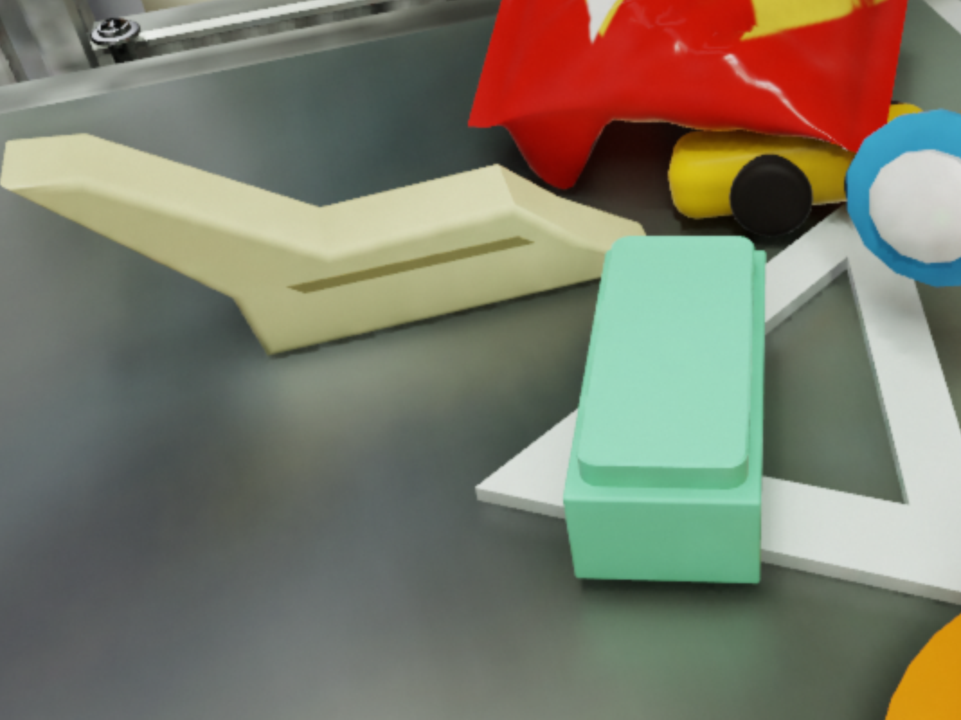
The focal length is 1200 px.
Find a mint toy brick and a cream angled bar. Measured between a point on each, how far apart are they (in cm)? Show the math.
Mint toy brick: at (652, 404), depth ≈ 16.8 cm
Cream angled bar: at (423, 251), depth ≈ 21.4 cm
Gap across the image ≈ 4.9 cm
Depth gap = 21.4 − 16.8 = 4.6 cm
Straight-line distance = √(gap across the image² + depth gap²) = √(4.9² + 4.6²) = 6.7 cm
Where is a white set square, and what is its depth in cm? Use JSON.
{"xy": [943, 558], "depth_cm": 17.5}
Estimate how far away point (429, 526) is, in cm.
18.9
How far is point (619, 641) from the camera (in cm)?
17.2
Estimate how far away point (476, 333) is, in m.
0.223
